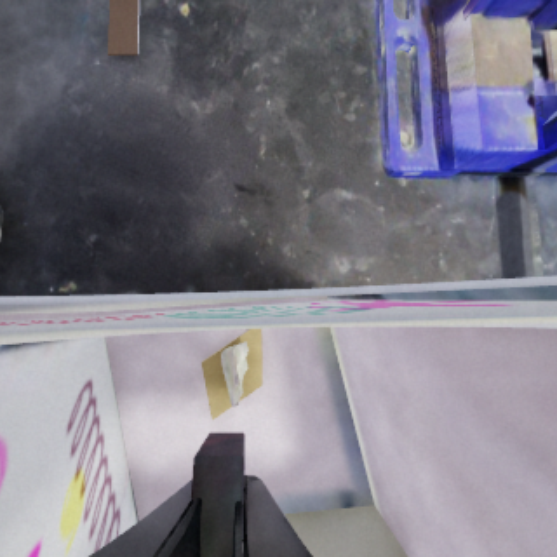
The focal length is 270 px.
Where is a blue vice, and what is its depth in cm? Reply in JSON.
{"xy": [488, 110], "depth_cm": 13.6}
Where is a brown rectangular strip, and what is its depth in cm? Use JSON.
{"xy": [124, 9], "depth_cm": 17.2}
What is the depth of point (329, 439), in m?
0.145
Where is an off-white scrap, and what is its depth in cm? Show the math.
Location: (234, 371)
Edges: (230, 401), (235, 344)
Size in pixels = sqrt((235 - 230)^2 + (401 - 344)^2) = 57 px
Physical size: about 2.6 cm
Depth = focal length * physical size / size in pixels = 270 * 2.6 / 57 = 12.3 cm
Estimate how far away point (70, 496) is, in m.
0.102
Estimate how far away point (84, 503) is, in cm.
10.8
